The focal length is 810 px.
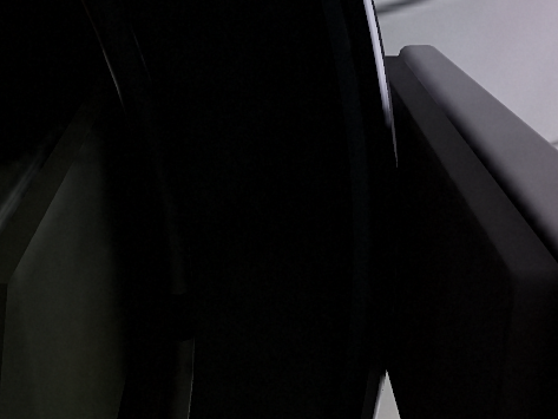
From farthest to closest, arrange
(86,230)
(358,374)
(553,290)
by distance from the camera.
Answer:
(358,374) → (86,230) → (553,290)

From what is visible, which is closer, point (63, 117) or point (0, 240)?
point (0, 240)

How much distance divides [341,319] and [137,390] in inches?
2.00

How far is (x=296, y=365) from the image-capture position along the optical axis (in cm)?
8.0

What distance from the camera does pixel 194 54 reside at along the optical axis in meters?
0.067

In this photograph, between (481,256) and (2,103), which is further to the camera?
(2,103)

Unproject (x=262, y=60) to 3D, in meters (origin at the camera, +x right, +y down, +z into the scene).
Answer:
(-0.001, -0.012, 0.069)

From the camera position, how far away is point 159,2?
0.065 metres

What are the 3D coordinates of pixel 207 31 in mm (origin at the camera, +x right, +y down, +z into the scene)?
(-6, -15, 67)

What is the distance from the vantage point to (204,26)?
0.219 ft

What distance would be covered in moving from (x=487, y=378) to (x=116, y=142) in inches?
1.79

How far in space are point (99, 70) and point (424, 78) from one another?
0.109 ft

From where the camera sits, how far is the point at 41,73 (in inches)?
6.11

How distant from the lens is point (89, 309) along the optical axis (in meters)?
0.064

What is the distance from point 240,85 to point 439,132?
0.056ft

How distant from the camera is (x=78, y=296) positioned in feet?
0.197

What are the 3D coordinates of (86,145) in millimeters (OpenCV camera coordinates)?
(-15, -5, 65)

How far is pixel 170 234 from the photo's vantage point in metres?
0.072

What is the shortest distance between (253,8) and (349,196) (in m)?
0.020

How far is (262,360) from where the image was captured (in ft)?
0.261

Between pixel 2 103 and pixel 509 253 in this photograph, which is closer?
pixel 509 253

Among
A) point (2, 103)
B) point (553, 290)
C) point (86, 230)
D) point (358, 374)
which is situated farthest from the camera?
point (2, 103)

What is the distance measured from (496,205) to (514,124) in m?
0.015
